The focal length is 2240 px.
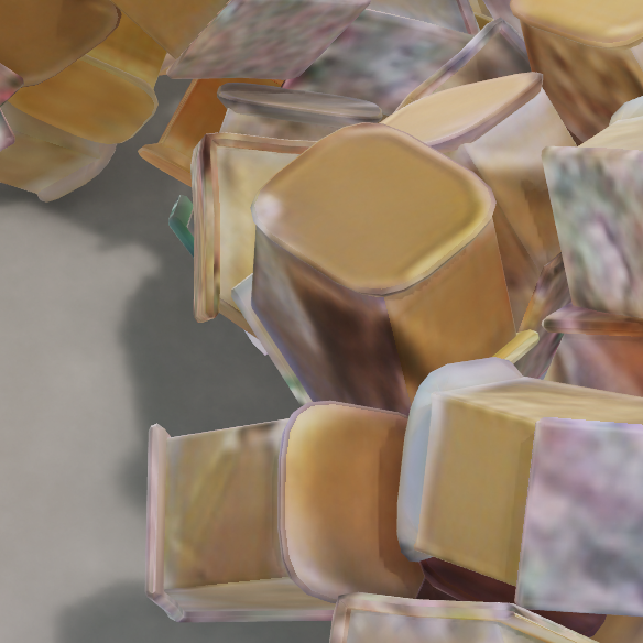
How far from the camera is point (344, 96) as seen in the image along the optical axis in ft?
2.426

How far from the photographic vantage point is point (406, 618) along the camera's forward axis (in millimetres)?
515

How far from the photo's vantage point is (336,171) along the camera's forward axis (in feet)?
1.847

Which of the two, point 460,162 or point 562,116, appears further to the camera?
point 562,116

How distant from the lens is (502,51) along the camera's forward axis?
683mm

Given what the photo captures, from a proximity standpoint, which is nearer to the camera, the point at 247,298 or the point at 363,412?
the point at 363,412

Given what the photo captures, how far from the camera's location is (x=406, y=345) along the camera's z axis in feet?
1.804

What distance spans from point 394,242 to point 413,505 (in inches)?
2.53

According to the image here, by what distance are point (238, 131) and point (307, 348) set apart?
0.131 m

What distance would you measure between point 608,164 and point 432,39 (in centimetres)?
18.3

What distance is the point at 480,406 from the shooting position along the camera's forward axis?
1.699 ft

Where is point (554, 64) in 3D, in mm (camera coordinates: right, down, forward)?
(68, -75, 654)

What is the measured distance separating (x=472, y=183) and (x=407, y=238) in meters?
0.024

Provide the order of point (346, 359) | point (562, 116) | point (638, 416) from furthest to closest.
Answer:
point (562, 116), point (346, 359), point (638, 416)

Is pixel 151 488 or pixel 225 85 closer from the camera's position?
pixel 151 488

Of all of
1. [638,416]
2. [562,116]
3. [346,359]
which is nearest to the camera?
[638,416]

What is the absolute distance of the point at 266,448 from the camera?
54.3cm

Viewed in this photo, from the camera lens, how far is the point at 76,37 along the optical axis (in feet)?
2.352

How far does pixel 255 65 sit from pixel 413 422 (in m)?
0.203

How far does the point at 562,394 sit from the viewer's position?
54.3 centimetres

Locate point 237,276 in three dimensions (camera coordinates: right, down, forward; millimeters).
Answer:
(-24, -13, 648)

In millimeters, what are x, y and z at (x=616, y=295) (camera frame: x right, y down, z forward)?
(74, -7, 565)

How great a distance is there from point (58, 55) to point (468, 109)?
0.581ft
